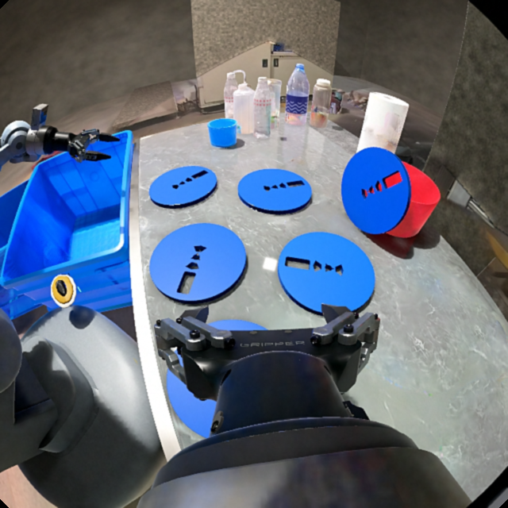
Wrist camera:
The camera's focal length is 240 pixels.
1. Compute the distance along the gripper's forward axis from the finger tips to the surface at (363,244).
23.8 centimetres in the pointing direction.
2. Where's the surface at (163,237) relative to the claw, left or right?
I'd say left.
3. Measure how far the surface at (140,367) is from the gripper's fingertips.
Approximately 41.0 centimetres.
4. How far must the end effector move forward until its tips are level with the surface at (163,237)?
25.1 centimetres more.
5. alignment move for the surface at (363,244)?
Translate 21.2 centimetres right and 4.7 centimetres up.
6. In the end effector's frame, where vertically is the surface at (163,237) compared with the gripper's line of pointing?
It's 6.0 centimetres up.
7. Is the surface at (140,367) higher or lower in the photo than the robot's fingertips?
The surface at (140,367) is lower in the photo.
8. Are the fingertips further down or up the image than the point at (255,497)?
In the image, the fingertips appear further up.
